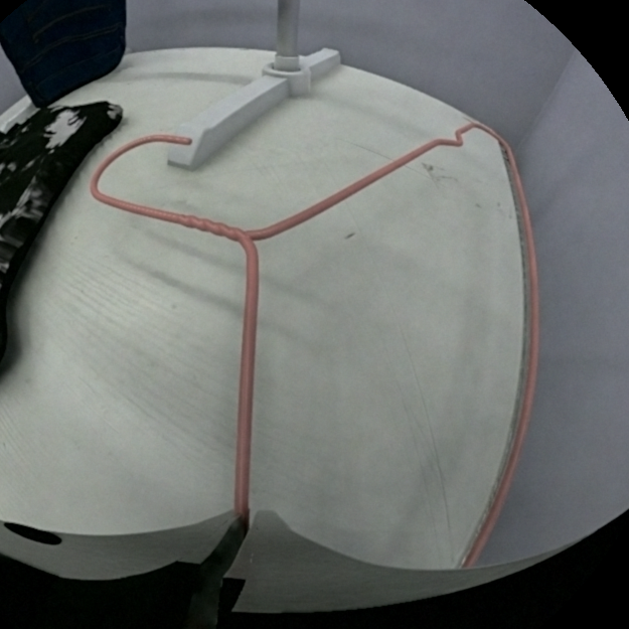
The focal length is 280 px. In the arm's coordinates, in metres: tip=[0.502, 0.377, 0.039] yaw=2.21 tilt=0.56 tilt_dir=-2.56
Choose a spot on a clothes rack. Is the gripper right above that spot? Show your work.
Clothes rack: at (244, 109)
Spot straight below the gripper: (255, 489)
Error right in the image ≈ -0.018 m
Error up in the image ≈ 0.265 m
Image right, in the arm's axes = (cos(yaw), sin(yaw)) = (cos(2.21), sin(2.21)) = (-0.597, 0.803)
Image up, in the arm's axes = (-sin(yaw), cos(yaw)) = (-0.803, -0.597)
Move = error right × image right + error up × image up = -0.018 × (-0.597, 0.803) + 0.265 × (-0.803, -0.597) = (-0.202, -0.173) m
Goal = tip + move = (0.502, 0.377) + (-0.202, -0.173) = (0.300, 0.204) m
Length of the move = √((-0.202)² + (-0.173)²) = 0.266 m
Lined up (within 0.02 m)? 0.266 ≥ 0.02, so no
